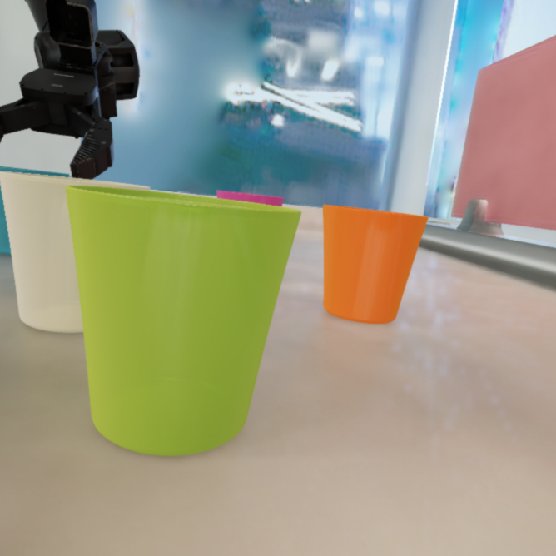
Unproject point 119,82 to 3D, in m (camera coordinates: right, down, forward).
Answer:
(-0.237, -0.290, 0.660)

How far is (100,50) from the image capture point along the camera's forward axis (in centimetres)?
57.2

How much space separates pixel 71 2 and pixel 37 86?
9.7cm

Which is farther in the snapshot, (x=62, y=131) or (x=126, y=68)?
(x=126, y=68)

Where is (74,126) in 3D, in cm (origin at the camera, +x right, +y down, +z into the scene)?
(-23.9, -17.8, 51.8)

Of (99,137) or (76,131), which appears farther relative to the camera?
(76,131)

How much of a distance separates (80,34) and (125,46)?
0.122 metres

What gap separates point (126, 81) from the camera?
66.4 cm

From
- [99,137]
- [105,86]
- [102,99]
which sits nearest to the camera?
[99,137]

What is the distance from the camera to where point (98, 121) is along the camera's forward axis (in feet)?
1.658

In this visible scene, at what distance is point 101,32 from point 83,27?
0.160 metres

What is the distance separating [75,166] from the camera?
44.0cm

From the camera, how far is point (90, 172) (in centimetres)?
46.0

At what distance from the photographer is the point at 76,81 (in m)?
0.521

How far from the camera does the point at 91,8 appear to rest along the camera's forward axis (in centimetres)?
48.7

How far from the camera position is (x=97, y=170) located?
0.470 metres

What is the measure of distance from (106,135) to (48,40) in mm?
255

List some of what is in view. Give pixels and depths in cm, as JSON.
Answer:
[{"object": "orange plastic cup", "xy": [360, 290], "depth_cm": 33.3}, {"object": "green plastic cup", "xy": [158, 321], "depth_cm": 13.1}]
